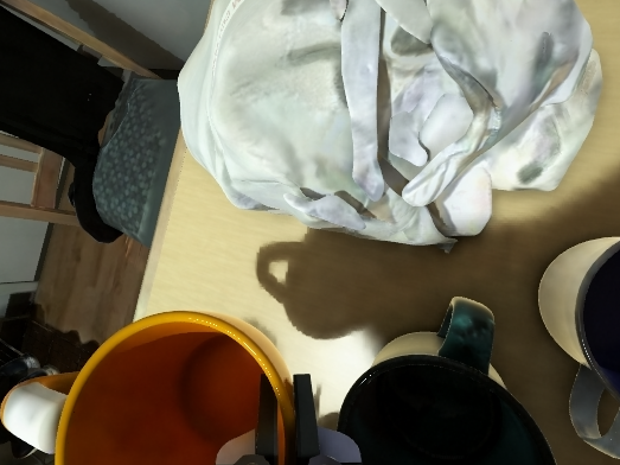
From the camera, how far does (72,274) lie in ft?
4.84

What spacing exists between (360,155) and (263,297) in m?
0.18

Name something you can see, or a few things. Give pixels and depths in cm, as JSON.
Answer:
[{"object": "white cloth bag", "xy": [447, 58], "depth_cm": 15.8}]

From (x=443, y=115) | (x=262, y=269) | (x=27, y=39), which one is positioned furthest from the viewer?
(x=27, y=39)

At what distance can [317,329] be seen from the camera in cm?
30.7

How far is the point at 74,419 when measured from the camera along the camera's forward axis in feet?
0.40

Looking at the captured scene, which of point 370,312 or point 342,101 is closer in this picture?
point 342,101

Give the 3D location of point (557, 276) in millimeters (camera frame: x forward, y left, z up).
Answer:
(227, -150, -26)

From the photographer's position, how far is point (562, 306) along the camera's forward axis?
0.21 meters

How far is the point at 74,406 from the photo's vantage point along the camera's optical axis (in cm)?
12.1

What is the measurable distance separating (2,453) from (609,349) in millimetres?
1778

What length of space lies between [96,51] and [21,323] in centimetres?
143.0

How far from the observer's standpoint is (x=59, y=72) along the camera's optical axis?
715 mm

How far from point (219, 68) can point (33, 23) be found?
1437 mm

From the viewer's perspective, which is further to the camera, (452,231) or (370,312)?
(370,312)

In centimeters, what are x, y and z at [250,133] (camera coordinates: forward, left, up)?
(18.2, 3.3, 5.5)

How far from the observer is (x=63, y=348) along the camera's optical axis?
4.799 ft

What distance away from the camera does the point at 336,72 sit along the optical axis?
0.19 m
